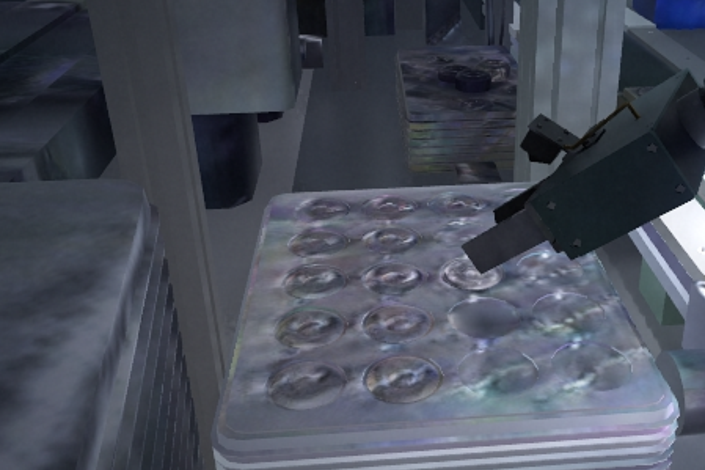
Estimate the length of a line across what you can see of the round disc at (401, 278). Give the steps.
Actual span ≈ 4.5 cm
Edge pixels: (364, 278), (423, 278)
Span in the image = 423 − 364 = 59 px
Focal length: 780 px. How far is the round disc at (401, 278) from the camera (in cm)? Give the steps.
Depth = focal length × actual span / span in the image = 780 × 4.5 / 59 = 59.5 cm
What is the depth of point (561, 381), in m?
0.479
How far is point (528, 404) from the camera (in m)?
0.460
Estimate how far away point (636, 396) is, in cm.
46.5
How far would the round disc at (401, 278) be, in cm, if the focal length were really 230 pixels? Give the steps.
Depth = focal length × actual span / span in the image = 230 × 4.5 / 59 = 17.5 cm
